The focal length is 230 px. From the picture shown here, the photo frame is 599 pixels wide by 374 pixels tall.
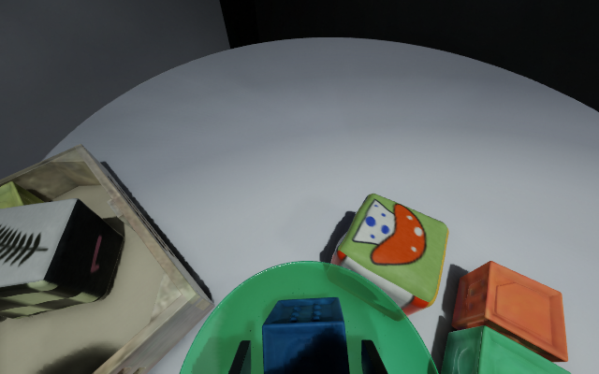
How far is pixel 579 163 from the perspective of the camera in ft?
1.162

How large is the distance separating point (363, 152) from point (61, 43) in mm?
689

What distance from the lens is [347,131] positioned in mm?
404

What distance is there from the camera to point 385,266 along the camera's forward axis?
0.174 meters

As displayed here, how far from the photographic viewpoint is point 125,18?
1.908ft

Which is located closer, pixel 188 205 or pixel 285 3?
pixel 188 205

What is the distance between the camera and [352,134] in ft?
1.309

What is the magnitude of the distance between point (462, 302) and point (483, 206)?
150mm

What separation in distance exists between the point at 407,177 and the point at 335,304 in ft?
0.758

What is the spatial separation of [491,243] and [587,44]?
2.376 feet

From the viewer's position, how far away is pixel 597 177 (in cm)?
33.6

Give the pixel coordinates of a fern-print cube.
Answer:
(53, 244)

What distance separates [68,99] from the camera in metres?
0.541

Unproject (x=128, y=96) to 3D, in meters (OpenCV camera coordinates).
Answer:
(-0.359, -0.190, 0.477)

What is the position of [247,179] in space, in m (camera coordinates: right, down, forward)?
(-0.076, -0.010, 0.334)

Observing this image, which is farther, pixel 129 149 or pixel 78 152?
pixel 129 149

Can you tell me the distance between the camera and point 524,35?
2.029 ft

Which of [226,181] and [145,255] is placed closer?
[145,255]
